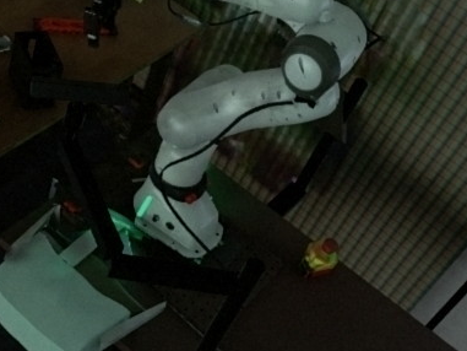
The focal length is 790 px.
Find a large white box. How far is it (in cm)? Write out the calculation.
Location: (52, 282)
Opposite edges: (11, 245), (114, 342)
Size in the image = sqrt((114 - 11)**2 + (342 - 245)**2) = 141 px
True size ~ 29.3 cm
Depth = focal length * true size / size in the image = 790 * 29.3 / 141 = 164.2 cm
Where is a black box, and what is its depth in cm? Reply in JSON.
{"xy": [18, 54], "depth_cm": 188.1}
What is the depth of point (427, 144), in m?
2.397
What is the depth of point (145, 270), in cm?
130.1
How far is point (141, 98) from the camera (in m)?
2.593
